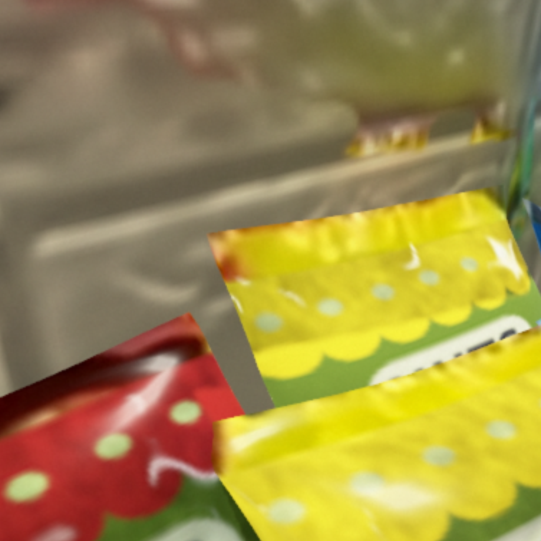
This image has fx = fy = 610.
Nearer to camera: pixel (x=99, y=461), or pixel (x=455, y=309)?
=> Pixel (x=99, y=461).
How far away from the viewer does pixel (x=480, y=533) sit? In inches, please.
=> About 3.3 inches.
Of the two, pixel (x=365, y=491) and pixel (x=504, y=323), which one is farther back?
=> Pixel (x=504, y=323).
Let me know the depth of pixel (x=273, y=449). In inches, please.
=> About 3.6 inches.
